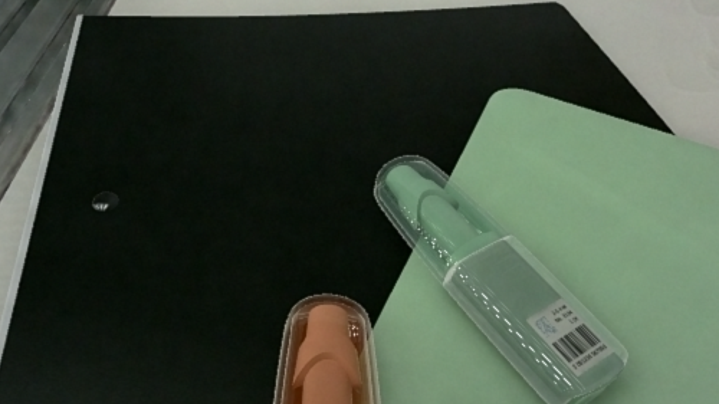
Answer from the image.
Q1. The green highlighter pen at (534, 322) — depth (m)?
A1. Close to 0.144 m.

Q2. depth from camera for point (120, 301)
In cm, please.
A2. Approximately 15.2 cm.

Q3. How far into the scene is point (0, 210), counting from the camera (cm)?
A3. Depth: 19.1 cm.

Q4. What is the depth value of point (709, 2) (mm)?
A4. The camera is 300 mm from point (709, 2).

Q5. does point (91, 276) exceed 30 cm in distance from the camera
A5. no

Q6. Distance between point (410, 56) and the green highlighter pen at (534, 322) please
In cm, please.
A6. About 14.4 cm apart.

